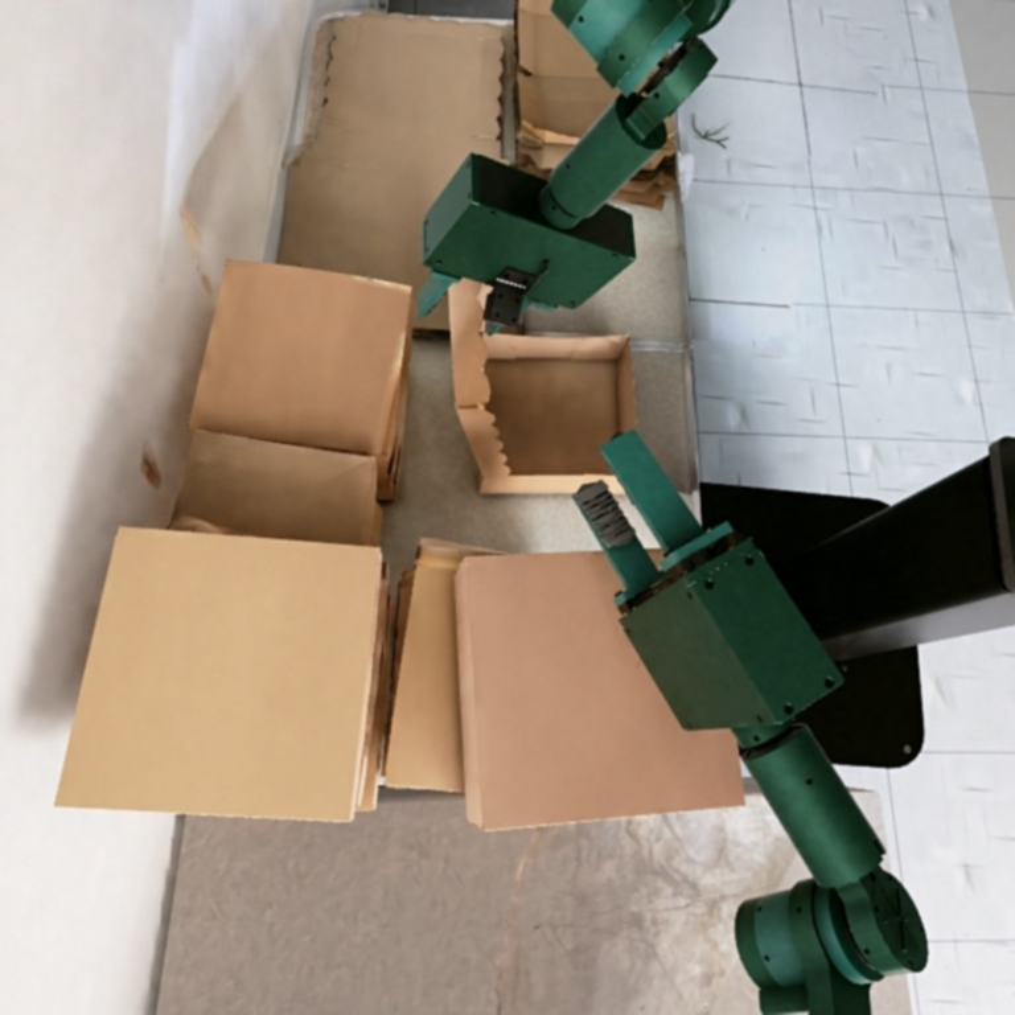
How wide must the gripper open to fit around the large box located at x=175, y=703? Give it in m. Approximately 0.21 m.
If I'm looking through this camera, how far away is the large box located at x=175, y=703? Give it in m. I'd estimate 0.55 m.
